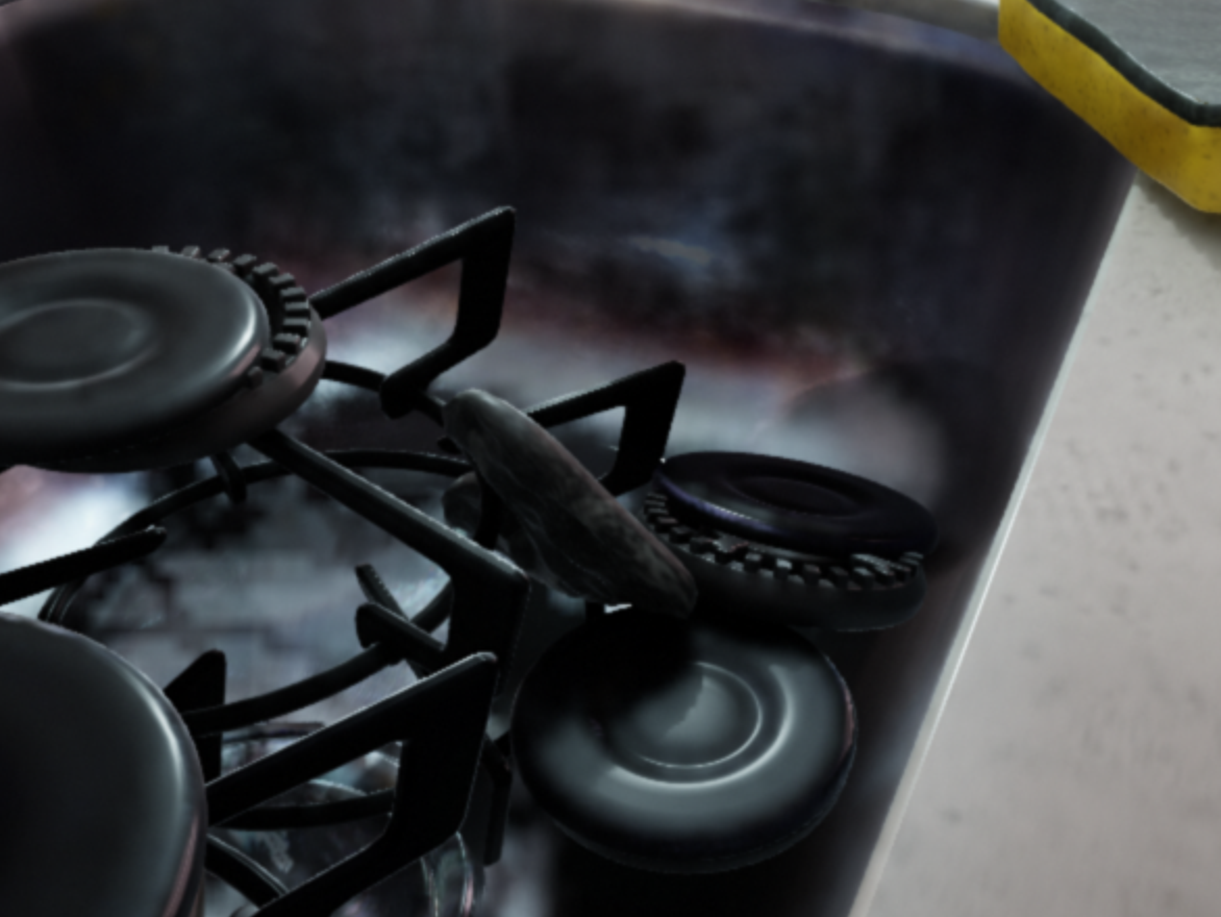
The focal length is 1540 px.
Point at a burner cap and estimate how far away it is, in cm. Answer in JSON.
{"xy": [26, 372], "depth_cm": 29.2}
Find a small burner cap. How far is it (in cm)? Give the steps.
Pixel: (778, 747)
Opposite edges: (511, 730), (856, 730)
Apparent size = 856 - 511 = 345 px
Actual size ~ 7.2 cm
Distance = focal length * actual size / apparent size = 1540 * 7.2 / 345 = 32.1 cm
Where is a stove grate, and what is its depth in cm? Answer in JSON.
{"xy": [384, 636], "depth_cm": 30.6}
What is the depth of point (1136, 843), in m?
0.164
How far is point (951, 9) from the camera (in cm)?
41.0
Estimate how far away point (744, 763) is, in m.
0.316
